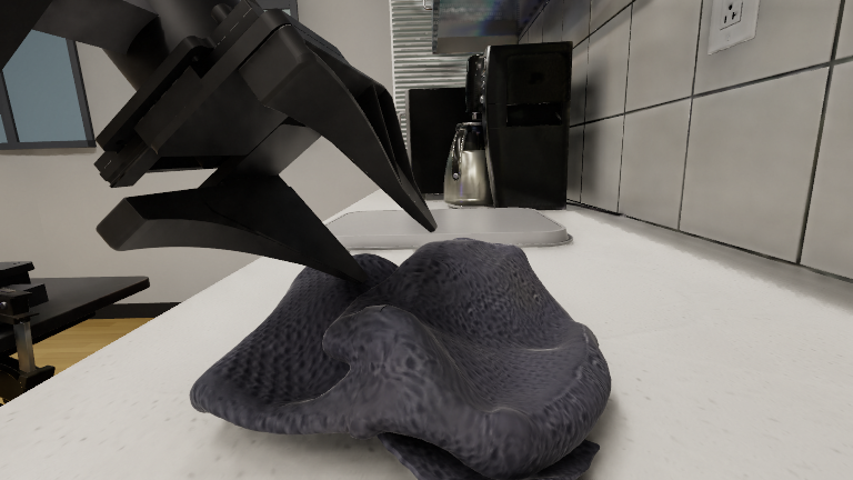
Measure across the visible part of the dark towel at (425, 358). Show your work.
Actual size ≈ 18.0 cm
Opposite edges: (221, 358), (605, 358)
Size in pixels = 605 - 221 = 384 px
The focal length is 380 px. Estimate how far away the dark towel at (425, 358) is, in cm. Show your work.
Depth = focal length × actual size / size in pixels = 380 × 18.0 / 384 = 17.8 cm
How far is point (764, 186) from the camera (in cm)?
44.5
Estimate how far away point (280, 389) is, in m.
0.168
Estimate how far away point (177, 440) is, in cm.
17.8
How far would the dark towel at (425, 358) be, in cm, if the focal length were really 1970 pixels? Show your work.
Depth = focal length × actual size / size in pixels = 1970 × 18.0 / 384 = 92.3 cm
